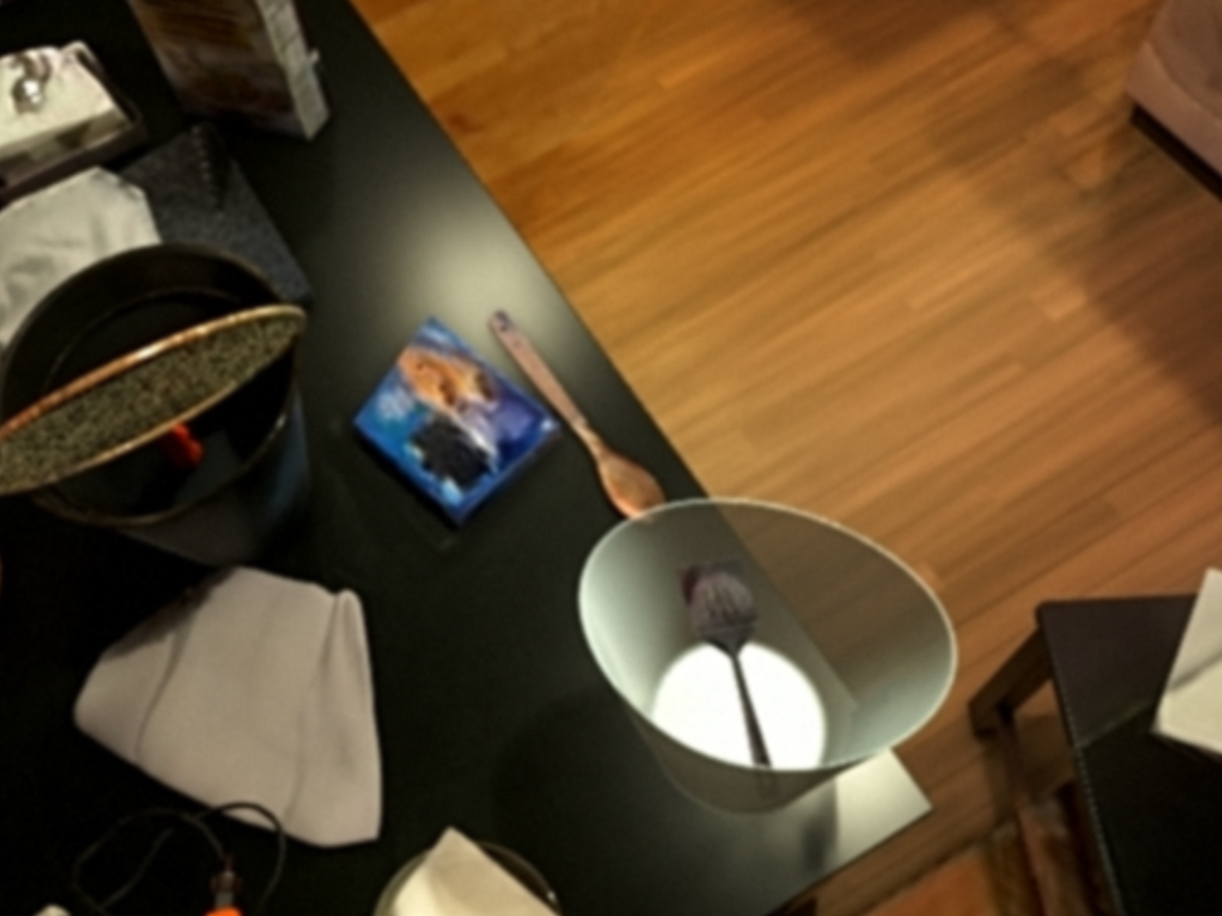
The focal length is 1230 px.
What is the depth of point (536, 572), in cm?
123.6
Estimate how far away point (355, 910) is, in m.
1.11
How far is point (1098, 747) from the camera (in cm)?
136.6
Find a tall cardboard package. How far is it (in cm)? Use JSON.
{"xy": [202, 34], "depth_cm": 143.7}
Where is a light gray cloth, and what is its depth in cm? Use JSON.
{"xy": [297, 654], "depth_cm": 120.0}
